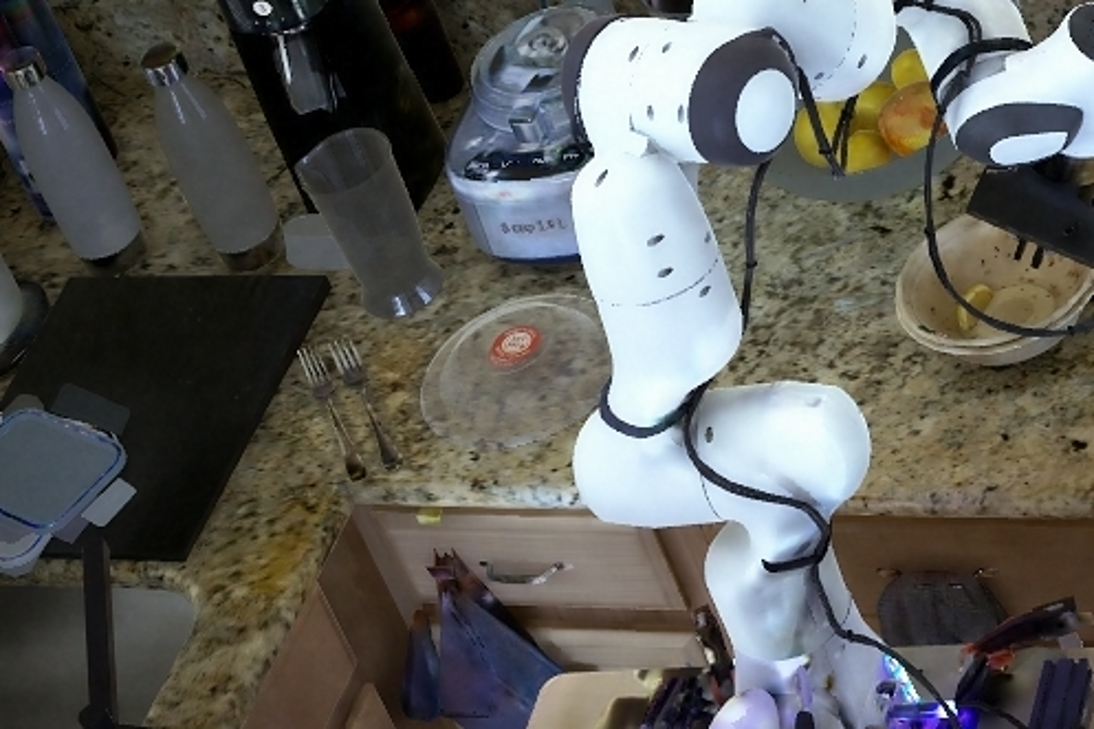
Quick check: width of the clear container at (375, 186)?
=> 0.08 meters
